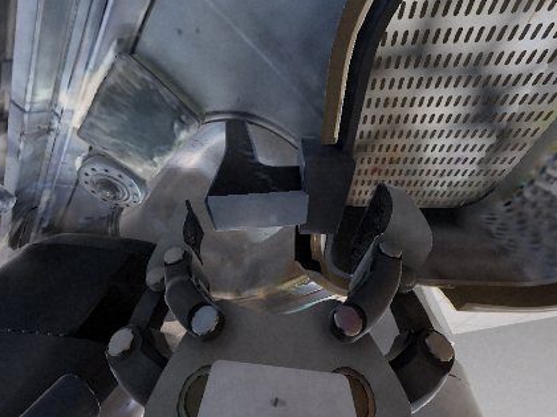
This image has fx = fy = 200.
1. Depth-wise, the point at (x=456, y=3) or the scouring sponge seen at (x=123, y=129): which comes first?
the point at (x=456, y=3)
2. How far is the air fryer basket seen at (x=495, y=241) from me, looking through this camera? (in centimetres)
21.4cm
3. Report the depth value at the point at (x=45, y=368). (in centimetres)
20.6cm
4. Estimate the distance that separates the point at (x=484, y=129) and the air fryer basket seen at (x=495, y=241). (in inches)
4.8in
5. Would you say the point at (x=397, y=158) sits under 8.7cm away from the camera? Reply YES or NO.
NO
